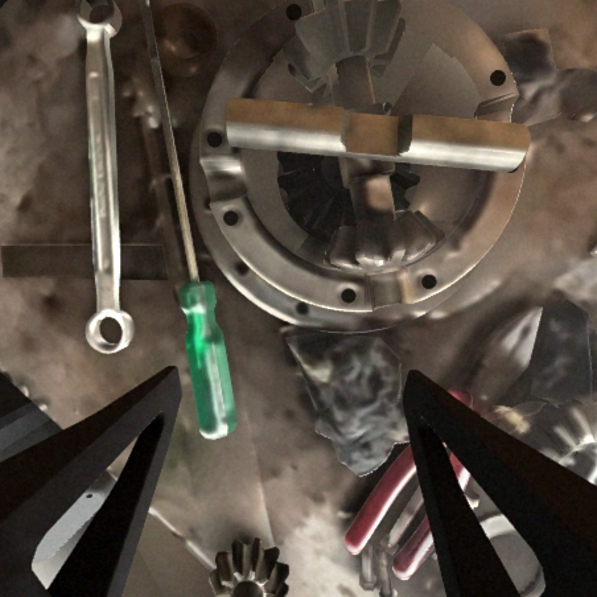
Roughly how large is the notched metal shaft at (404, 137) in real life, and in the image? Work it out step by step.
Physical size: about 12.9 cm
Edge pixels: (223, 121), (528, 149)
Apparent size = sqrt((528 - 223)^2 + (149 - 121)^2) = 306 px
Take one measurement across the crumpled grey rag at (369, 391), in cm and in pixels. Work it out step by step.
Physical size: about 6.3 cm
Edge pixels: (314, 409), (401, 381)
Apparent size = sqrt((401 - 314)^2 + (409 - 381)^2) = 91 px
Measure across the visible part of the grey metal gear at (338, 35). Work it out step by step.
Physical size: about 4.8 cm
Edge pixels: (301, 18), (392, 60)
Apparent size = sqrt((392 - 301)^2 + (60 - 18)^2) = 100 px
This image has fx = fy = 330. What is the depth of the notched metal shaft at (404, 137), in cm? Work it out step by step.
Depth = focal length * physical size / apparent size = 330 * 12.9 / 306 = 13.9 cm
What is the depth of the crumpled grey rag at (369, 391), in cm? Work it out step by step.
Depth = focal length * physical size / apparent size = 330 * 6.3 / 91 = 22.8 cm
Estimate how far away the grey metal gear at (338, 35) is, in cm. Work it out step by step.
Depth = focal length * physical size / apparent size = 330 * 4.8 / 100 = 15.8 cm
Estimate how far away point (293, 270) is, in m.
0.171
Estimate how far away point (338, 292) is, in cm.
17.1
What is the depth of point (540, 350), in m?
0.233
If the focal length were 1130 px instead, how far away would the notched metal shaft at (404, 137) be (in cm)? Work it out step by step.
Depth = focal length * physical size / apparent size = 1130 * 12.9 / 306 = 47.6 cm
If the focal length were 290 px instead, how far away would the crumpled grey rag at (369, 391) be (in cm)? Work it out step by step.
Depth = focal length * physical size / apparent size = 290 * 6.3 / 91 = 20.1 cm
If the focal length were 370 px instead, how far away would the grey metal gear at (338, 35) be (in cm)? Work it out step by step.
Depth = focal length * physical size / apparent size = 370 * 4.8 / 100 = 17.8 cm
